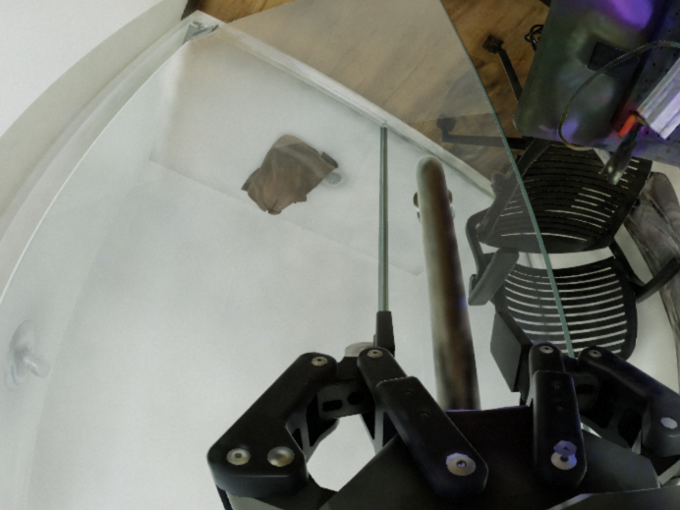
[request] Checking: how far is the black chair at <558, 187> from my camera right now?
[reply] 33.5 inches
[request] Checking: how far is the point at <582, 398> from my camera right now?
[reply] 4.1 inches
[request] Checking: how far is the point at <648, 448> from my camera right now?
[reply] 2.5 inches
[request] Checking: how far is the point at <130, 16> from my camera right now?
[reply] 22.7 inches
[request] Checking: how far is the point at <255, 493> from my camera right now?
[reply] 2.8 inches
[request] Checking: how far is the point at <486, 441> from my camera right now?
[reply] 3.0 inches
